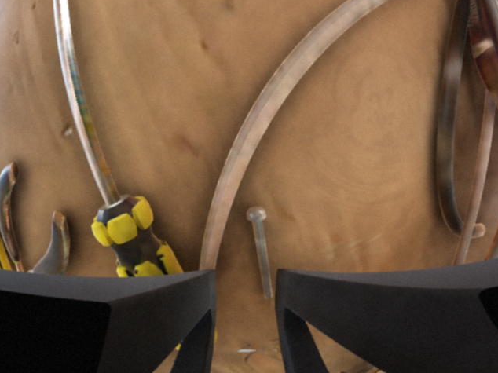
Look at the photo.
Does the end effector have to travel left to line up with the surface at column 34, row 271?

yep

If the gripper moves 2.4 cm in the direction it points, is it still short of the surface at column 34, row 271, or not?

nope

